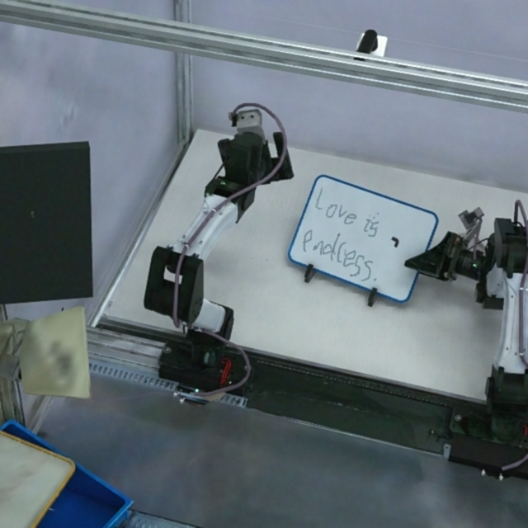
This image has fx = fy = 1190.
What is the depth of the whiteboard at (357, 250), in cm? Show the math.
Physical size ≈ 21.1 cm
Endpoints: (346, 282), (379, 194)
Size in pixels = √((379 − 346)² + (282 − 194)²) = 94 px
Distance = focal length × physical size / size in pixels = 1190 × 21.1 / 94 = 267.1 cm
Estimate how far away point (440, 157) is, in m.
2.958
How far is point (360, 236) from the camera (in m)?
2.641
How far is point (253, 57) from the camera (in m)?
1.569
